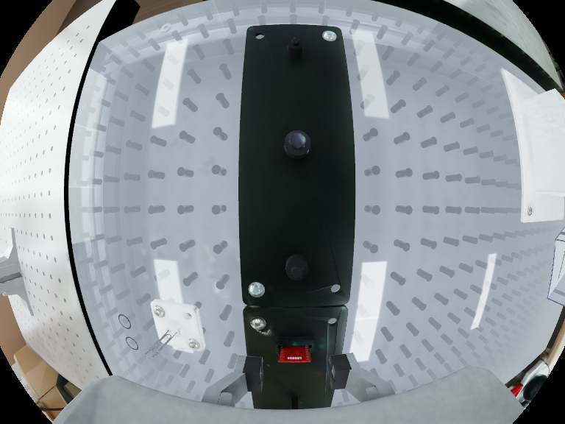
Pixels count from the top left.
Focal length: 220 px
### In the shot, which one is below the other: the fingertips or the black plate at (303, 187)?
The fingertips.

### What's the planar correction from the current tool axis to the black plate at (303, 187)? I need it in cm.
Right: 0.4 centimetres, then up: 10.8 centimetres.

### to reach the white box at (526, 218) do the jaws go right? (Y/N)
Y.

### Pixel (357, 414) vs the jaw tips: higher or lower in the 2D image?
Lower.

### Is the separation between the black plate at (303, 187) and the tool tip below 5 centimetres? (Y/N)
N.

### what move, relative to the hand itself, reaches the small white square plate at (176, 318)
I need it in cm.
Left: 8.5 centimetres, then up: 1.6 centimetres, then forward: 1.9 centimetres.

